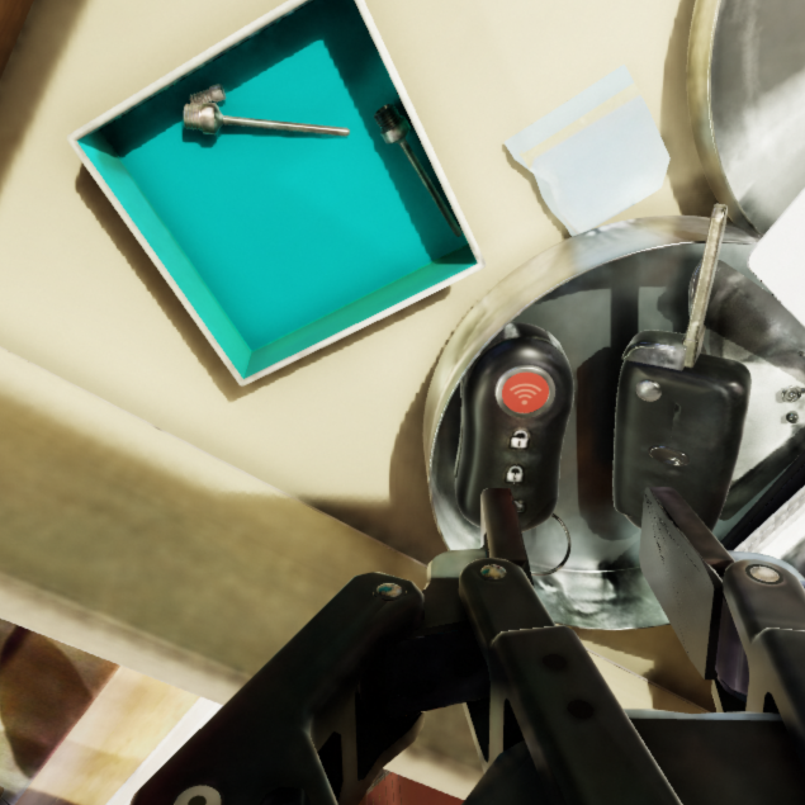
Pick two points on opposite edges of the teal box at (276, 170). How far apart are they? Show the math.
Physical span ≈ 7.2 cm
Edges: (205, 50), (368, 325)
Apparent span = sqrt((368 - 205)^2 + (325 - 50)^2) = 320 px
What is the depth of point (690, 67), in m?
0.160
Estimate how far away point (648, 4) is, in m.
0.159
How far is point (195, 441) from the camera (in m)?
0.211
